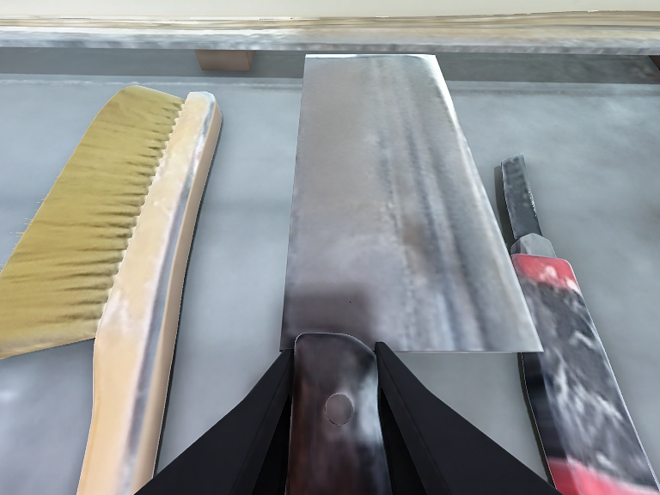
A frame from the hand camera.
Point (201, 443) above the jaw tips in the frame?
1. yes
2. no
2. no
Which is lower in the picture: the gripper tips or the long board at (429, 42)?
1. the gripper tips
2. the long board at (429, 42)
1. the gripper tips
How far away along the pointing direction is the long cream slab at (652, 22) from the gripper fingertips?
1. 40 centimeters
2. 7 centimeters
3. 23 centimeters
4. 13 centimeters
3. 23 centimeters
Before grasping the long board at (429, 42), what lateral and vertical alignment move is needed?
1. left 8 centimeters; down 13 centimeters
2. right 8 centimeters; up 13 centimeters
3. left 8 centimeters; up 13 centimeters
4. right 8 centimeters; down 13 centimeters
2. right 8 centimeters; up 13 centimeters
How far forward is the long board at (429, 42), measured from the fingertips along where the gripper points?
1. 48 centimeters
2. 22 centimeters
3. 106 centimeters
2. 22 centimeters
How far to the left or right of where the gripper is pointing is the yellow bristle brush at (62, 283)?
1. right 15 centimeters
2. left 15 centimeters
2. left 15 centimeters
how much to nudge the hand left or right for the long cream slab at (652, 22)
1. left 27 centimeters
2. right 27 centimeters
2. right 27 centimeters
